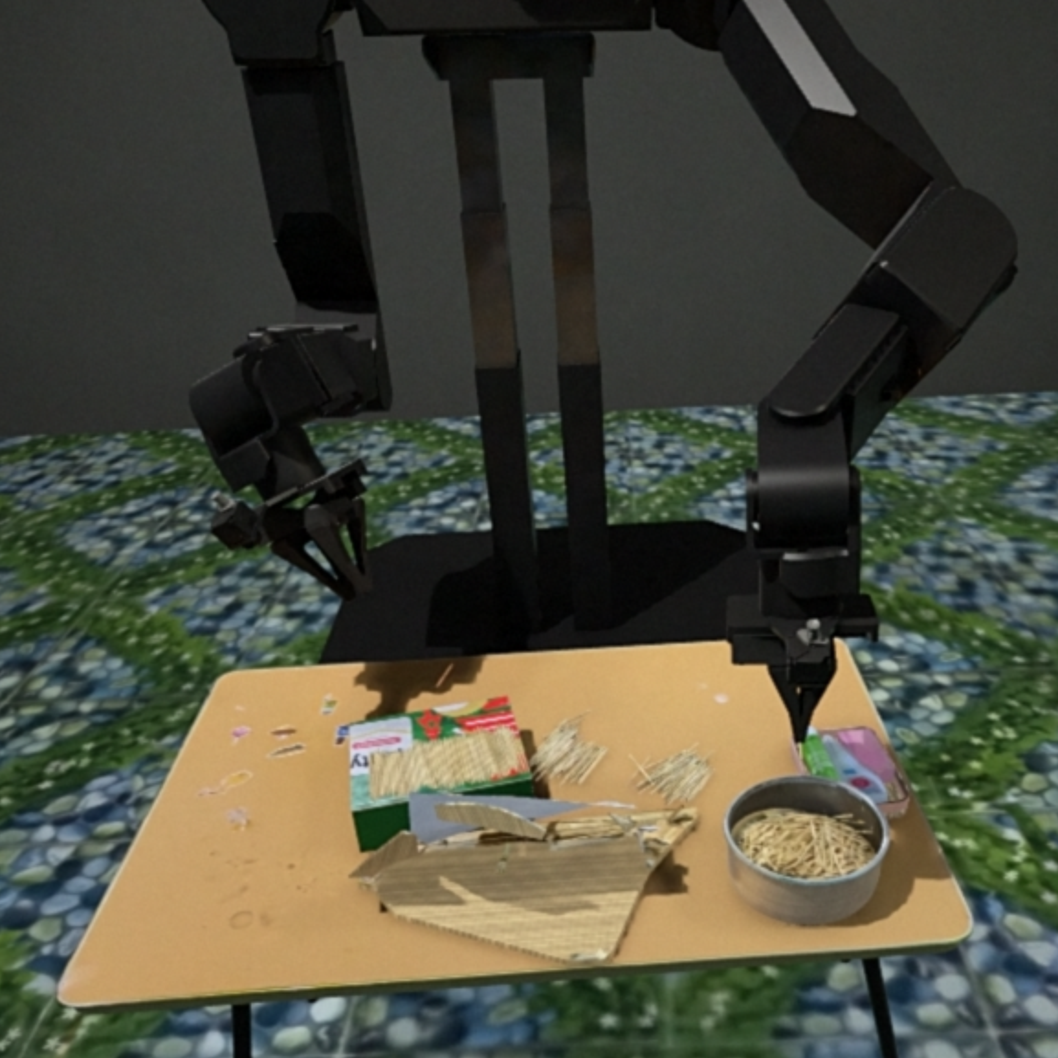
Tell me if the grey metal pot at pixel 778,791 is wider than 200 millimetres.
no
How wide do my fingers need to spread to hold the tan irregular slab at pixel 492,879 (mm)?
~106 millimetres
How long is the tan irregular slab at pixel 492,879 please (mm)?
~202 millimetres
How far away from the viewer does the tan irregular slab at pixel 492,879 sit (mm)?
~763 millimetres
